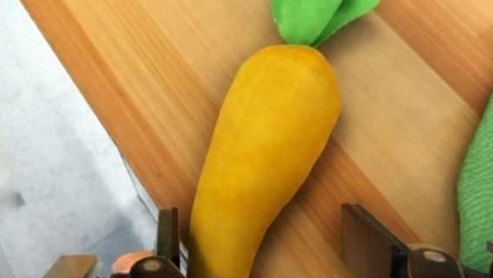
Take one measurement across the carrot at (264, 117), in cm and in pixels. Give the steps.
Physical size ~ 4.0 cm
Opposite edges: (223, 102), (326, 141)
Size in the image = sqrt((326 - 223)**2 + (141 - 102)**2) = 110 px
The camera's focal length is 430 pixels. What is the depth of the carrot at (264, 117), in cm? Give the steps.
Depth = focal length * physical size / size in the image = 430 * 4.0 / 110 = 15.6 cm
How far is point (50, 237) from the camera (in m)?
0.710
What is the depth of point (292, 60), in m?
0.158
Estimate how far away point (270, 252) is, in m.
0.167
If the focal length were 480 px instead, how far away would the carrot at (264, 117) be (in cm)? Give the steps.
Depth = focal length * physical size / size in the image = 480 * 4.0 / 110 = 17.5 cm
